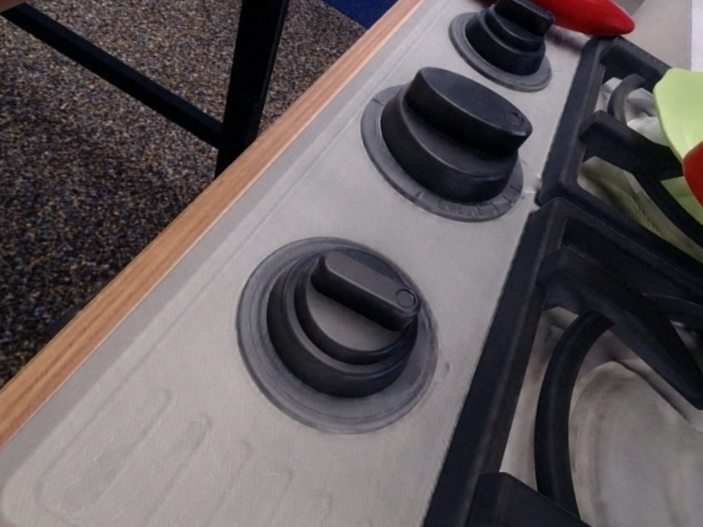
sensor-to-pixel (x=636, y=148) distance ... 173 mm
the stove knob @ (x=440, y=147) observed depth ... 147 mm
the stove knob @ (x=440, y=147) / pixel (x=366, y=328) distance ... 69 mm
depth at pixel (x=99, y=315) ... 114 mm
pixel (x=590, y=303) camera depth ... 130 mm
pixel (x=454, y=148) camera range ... 149 mm
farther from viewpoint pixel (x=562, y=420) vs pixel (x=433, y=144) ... pixel (x=433, y=144)
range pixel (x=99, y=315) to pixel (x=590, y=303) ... 121 mm
